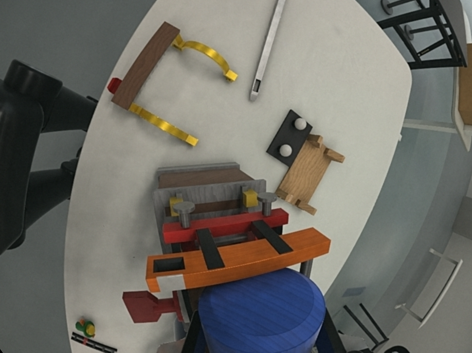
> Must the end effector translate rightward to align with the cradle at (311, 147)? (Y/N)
Y
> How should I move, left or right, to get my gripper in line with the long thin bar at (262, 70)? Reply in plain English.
To reach the long thin bar at (262, 70), the hand has to go right.
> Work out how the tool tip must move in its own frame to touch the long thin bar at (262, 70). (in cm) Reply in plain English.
In the end effector's own frame, reaching the long thin bar at (262, 70) takes a move of 1.2 cm right, 21.3 cm up and 20.8 cm forward.
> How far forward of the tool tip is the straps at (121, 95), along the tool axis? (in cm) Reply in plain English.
The forward offset of the straps at (121, 95) from the gripper's fingertips along the gripper's pointing direction is 11.4 cm.
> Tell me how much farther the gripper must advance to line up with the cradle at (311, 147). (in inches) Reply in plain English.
The forward distance from the fingertips along the approach axis to the cradle at (311, 147) is 10.1 in.
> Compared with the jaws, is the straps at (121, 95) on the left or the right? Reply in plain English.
Horizontally, the straps at (121, 95) is offset from the gripper to the left.
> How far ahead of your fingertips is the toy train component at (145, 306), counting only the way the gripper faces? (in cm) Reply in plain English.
Counting only the direction the gripper points, the toy train component at (145, 306) is ahead of the jaw tips by 4.5 cm.
